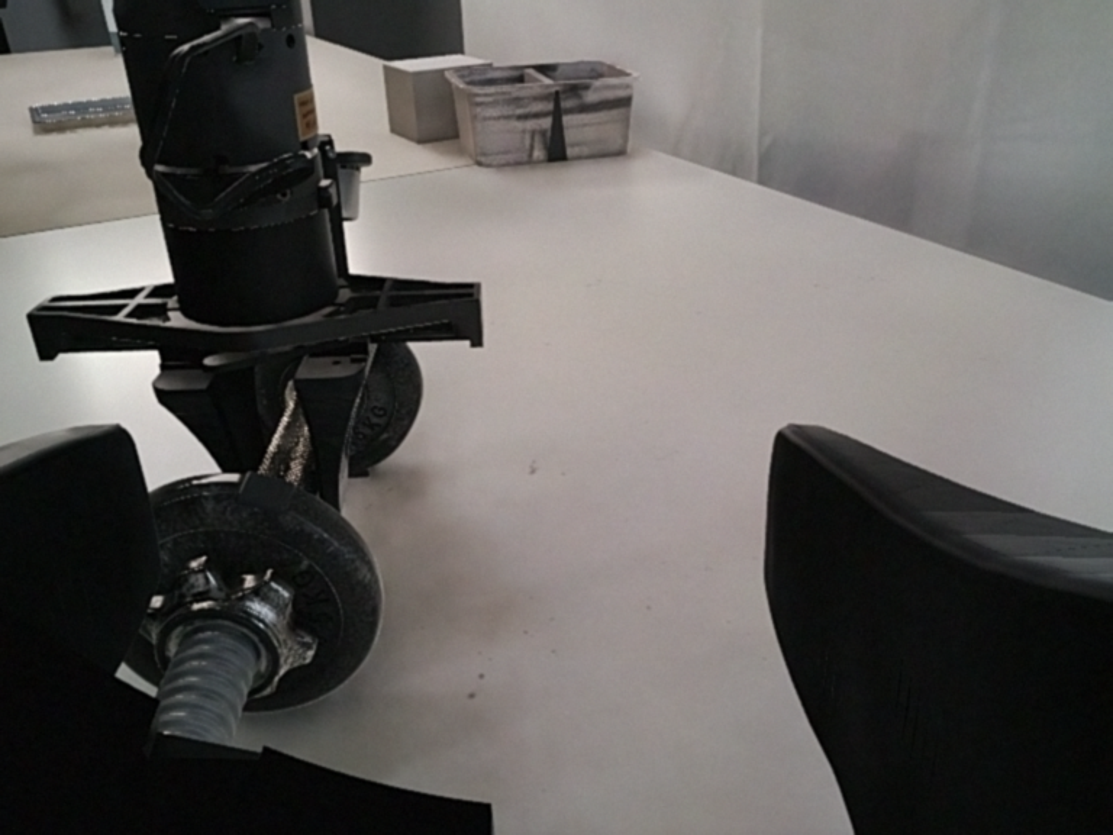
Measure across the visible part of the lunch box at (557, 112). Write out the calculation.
Real size ≈ 19.6 cm
Edges: (458, 119), (631, 107)
Size in the image = √((631 − 458)² + (119 − 107)²) = 173 px
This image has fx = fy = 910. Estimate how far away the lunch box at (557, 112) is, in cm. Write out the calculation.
Distance from the camera = focal length × real size ÷ size in the image = 910 × 19.6 ÷ 173 = 103.1 cm
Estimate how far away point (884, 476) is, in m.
0.08
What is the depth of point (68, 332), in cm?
32.9
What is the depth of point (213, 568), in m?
0.28
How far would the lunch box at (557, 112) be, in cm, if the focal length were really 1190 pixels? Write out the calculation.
Distance from the camera = focal length × real size ÷ size in the image = 1190 × 19.6 ÷ 173 = 134.8 cm
